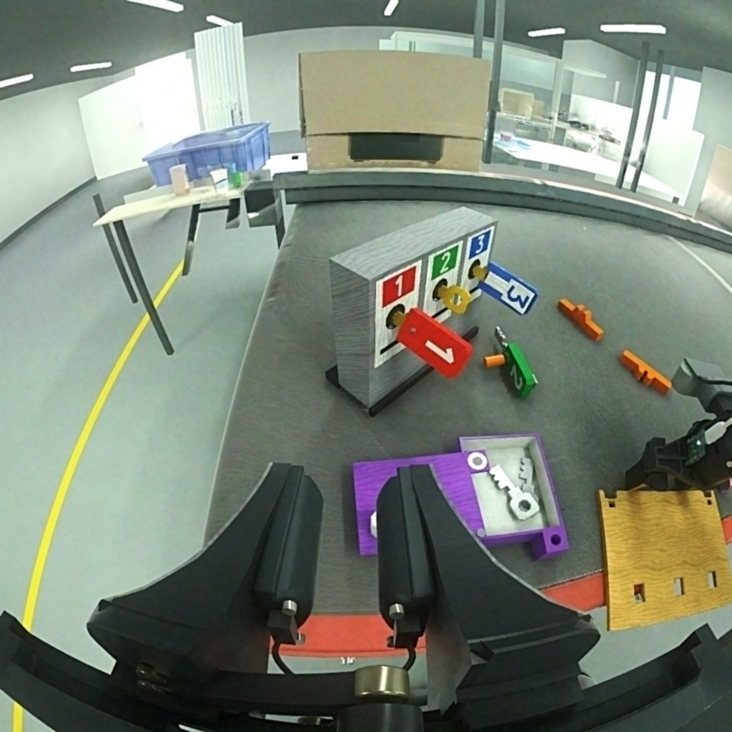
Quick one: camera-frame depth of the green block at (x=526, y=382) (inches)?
15.7 inches
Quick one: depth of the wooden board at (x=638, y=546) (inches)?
10.5 inches
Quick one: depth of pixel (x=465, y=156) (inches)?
37.6 inches
